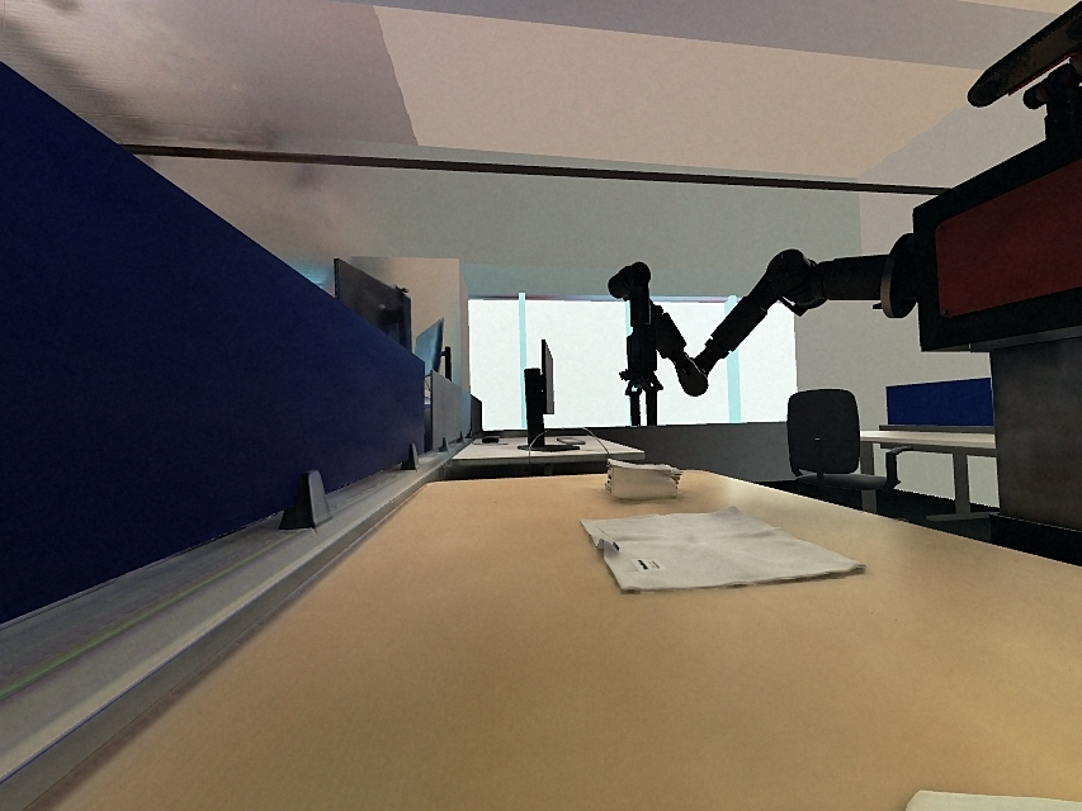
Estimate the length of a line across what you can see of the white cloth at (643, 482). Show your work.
True size: about 15.2 cm
Endpoints: (611, 478), (675, 486)
Size in pixels = sqrt((675 - 611)^2 + (486 - 478)^2) = 64 px
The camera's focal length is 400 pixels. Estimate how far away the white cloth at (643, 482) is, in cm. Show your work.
Depth = focal length * true size / size in pixels = 400 * 15.2 / 64 = 95.0 cm
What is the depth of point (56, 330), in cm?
23.9
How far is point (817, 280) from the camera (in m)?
0.911
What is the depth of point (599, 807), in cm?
19.5
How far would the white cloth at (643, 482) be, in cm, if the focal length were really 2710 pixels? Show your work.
Depth = focal length * true size / size in pixels = 2710 * 15.2 / 64 = 643.6 cm
